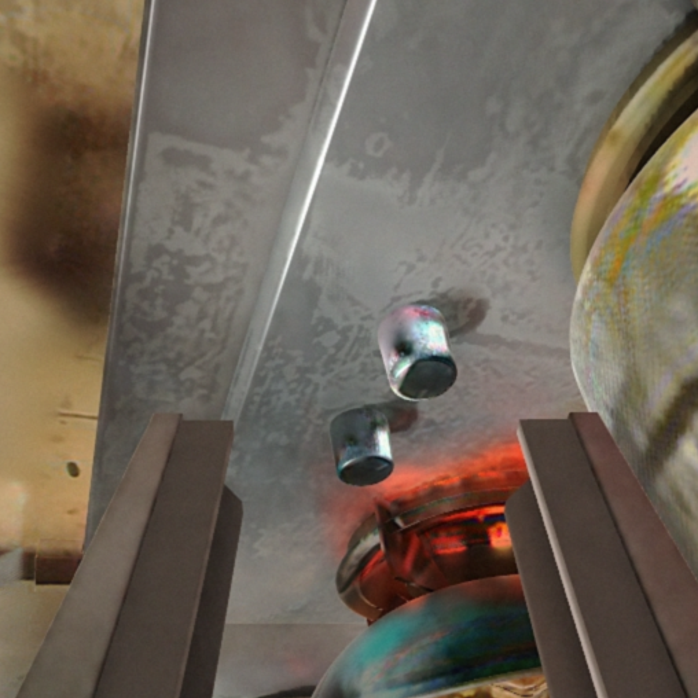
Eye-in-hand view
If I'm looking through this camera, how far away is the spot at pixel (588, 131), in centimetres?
33.5 centimetres.
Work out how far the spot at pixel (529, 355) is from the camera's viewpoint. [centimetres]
45.0 centimetres from the camera.
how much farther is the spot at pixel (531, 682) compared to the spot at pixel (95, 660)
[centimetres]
About 37.3 centimetres further away.
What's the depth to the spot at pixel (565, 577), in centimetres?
The camera is 8.3 centimetres from the spot at pixel (565, 577).
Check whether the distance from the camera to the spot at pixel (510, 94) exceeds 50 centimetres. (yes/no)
no
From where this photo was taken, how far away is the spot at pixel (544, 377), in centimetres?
I'd estimate 46.8 centimetres.
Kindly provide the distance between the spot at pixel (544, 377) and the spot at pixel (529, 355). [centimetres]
2.8 centimetres or so.
